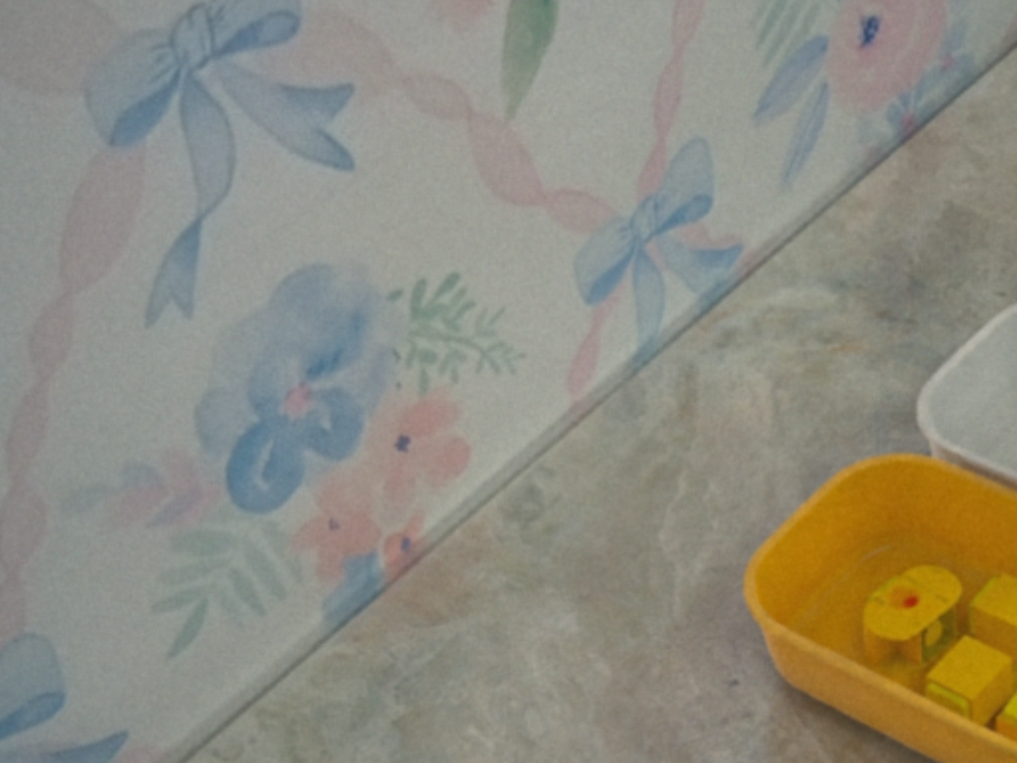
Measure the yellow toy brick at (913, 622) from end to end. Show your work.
Actual size: about 6.1 cm
Opposite edges: (913, 568), (913, 672)
Size in the image = 672 - 568 = 104 px
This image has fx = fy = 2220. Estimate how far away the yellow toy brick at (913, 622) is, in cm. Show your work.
Depth = focal length * actual size / size in the image = 2220 * 6.1 / 104 = 130.2 cm
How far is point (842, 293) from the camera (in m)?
1.53
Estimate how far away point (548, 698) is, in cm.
129.5
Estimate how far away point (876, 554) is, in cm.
134.7
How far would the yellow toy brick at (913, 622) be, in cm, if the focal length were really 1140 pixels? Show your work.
Depth = focal length * actual size / size in the image = 1140 * 6.1 / 104 = 66.9 cm
